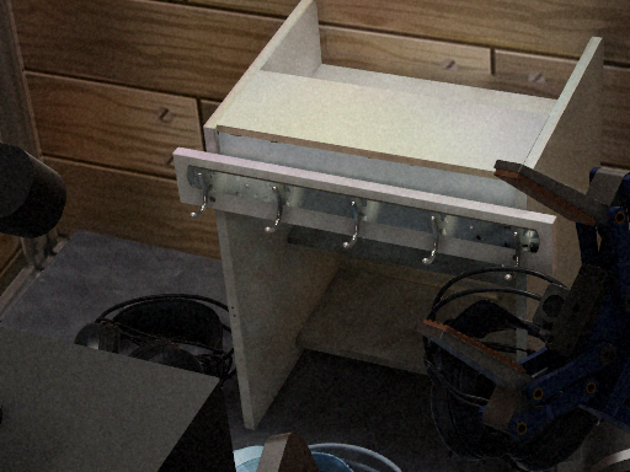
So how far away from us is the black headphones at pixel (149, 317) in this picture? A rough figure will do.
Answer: 2.1 metres
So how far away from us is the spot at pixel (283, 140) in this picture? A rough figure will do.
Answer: 1.7 metres
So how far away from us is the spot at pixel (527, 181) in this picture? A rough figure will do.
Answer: 0.8 metres
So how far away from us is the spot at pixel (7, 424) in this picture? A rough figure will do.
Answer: 1.1 metres
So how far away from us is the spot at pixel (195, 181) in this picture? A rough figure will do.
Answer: 1.8 metres
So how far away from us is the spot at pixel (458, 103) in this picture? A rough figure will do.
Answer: 1.7 metres
